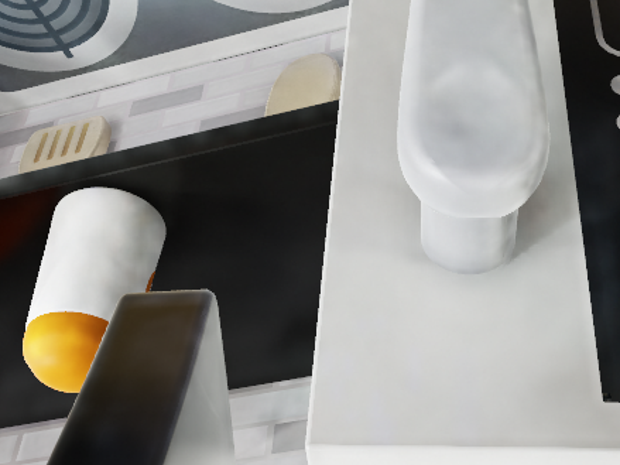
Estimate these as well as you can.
Query: Find the depth of pixel [215, 371].
A. 4.2 cm B. 8.0 cm
Result: B
Query: Find the depth of pixel [493, 17].
A. 13.4 cm B. 29.0 cm
Result: A
Query: Find the depth of pixel [591, 212].
A. 14.7 cm B. 46.6 cm C. 21.6 cm D. 31.7 cm
Result: A
Query: Find the depth of pixel [84, 335].
A. 28.9 cm B. 50.1 cm
Result: A
Query: Find the depth of pixel [475, 339].
A. 2.9 cm B. 13.5 cm C. 6.2 cm
Result: B
Query: Find the depth of pixel [62, 225].
A. 31.3 cm B. 55.7 cm C. 9.9 cm D. 17.6 cm
Result: A
